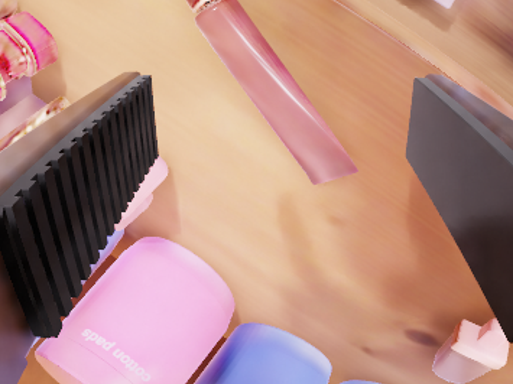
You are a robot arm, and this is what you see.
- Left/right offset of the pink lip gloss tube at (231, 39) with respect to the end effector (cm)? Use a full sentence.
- The arm's lateral step to align the jaws with the pink lip gloss tube at (231, 39) is 1.9 cm left.
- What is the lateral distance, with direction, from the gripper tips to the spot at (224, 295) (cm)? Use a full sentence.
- Measured left/right from the fingertips, the spot at (224, 295) sits 4.0 cm left.
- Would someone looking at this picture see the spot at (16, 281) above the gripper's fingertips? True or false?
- False.
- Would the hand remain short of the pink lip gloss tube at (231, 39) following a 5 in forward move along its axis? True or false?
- false
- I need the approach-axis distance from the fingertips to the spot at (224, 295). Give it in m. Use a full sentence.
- Along the tool axis, the spot at (224, 295) sits beyond the tool tip by 0.144 m.
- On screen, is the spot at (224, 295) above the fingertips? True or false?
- False.
